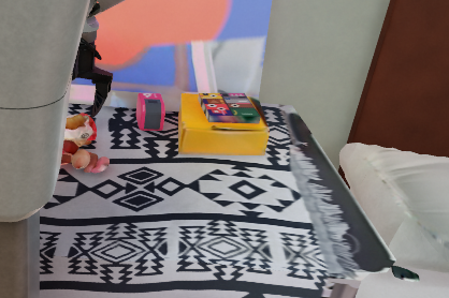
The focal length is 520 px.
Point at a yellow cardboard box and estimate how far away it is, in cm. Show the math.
Position in the image: (230, 140)
Opposite edges: (178, 124), (267, 124)
Size in the image = 267 − 178 = 89 px
True size ≈ 18.8 cm
Depth = focal length × true size ÷ size in the image = 520 × 18.8 ÷ 89 = 109.8 cm
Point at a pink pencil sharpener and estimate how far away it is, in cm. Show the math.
Position in the image: (149, 104)
Opposite edges: (150, 93), (150, 130)
Size in the image = 130 − 93 = 37 px
True size ≈ 8.6 cm
Depth = focal length × true size ÷ size in the image = 520 × 8.6 ÷ 37 = 120.9 cm
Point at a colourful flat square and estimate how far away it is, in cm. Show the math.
Position in the image: (215, 112)
Opposite edges: (202, 107), (255, 108)
Size in the image = √((255 − 202)² + (108 − 107)²) = 53 px
True size ≈ 11.4 cm
Depth = focal length × true size ÷ size in the image = 520 × 11.4 ÷ 53 = 111.8 cm
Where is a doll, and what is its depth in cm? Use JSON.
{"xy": [91, 159], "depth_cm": 98.6}
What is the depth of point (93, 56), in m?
1.027
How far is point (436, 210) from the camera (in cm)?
122.5
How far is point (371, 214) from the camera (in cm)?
126.0
